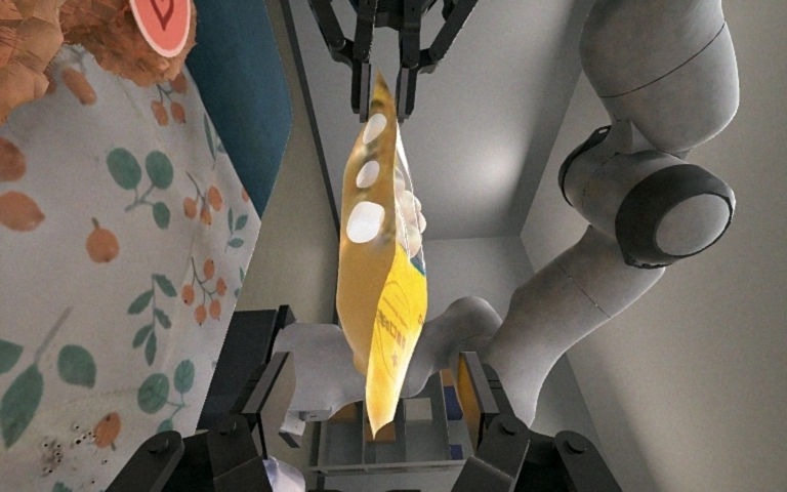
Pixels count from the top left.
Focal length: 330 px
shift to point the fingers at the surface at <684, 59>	271 millimeters to the right, 167 millimeters up
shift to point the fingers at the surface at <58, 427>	191 millimeters to the left, 62 millimeters down
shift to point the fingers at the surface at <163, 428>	188 millimeters to the left, 134 millimeters down
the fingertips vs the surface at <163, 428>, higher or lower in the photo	higher
